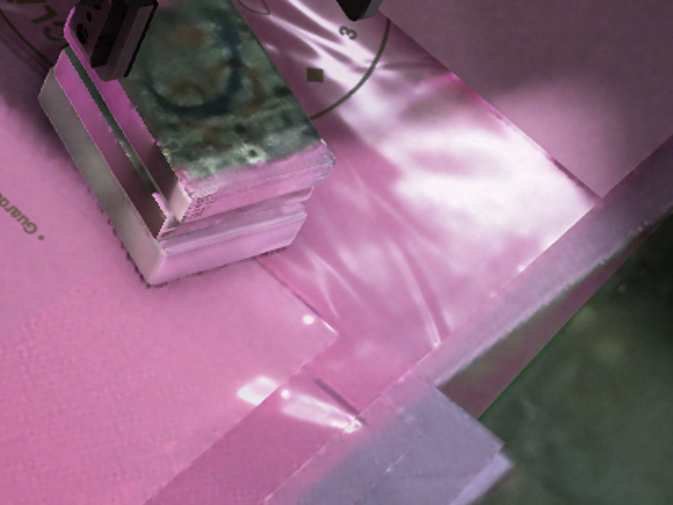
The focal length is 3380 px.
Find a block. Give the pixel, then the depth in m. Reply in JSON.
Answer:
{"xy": [134, 188], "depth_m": 1.059}

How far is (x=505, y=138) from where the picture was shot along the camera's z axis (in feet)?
3.836

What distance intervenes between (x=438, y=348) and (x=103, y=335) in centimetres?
11.6

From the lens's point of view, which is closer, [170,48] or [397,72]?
[170,48]

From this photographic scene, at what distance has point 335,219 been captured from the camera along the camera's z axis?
3.681ft

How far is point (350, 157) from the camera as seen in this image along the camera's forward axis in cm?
114.1

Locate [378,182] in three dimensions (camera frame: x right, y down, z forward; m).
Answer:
(0.014, -0.024, 1.138)

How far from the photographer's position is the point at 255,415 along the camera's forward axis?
1061 millimetres

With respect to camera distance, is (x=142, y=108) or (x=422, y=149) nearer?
(x=142, y=108)

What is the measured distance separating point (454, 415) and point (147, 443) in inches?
4.21

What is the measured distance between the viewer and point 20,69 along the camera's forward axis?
3.644 ft

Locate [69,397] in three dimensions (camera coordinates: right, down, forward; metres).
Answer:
(-0.082, 0.045, 1.041)

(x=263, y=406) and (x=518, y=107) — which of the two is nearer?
(x=263, y=406)

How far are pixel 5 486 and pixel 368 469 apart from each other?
120 mm

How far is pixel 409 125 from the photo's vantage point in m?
1.159

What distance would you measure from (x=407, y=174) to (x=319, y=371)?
0.318ft

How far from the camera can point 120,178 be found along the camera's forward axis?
1066mm

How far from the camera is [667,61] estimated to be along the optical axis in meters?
1.211
